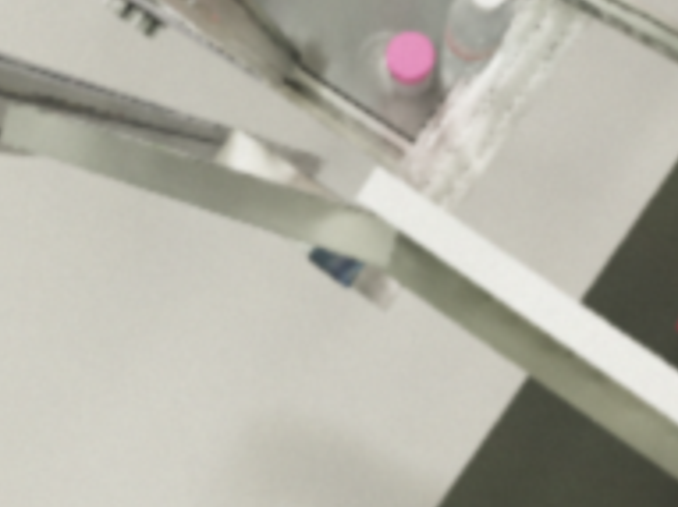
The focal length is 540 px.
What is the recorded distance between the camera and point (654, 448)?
30.4 centimetres

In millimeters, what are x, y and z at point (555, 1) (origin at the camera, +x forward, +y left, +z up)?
(637, -270, 328)

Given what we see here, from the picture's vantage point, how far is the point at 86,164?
0.300 metres

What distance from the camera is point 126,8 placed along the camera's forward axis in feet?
2.324

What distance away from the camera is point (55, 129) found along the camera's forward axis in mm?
299

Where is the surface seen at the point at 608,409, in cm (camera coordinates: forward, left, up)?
(30.1, -13.2, -6.8)

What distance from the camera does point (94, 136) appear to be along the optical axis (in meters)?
0.297

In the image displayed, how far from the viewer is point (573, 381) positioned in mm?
299

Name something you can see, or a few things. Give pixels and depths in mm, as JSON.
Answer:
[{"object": "water bottle", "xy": [473, 40], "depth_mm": 489}]

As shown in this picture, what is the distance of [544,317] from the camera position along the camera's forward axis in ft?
0.912

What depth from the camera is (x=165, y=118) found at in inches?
20.07
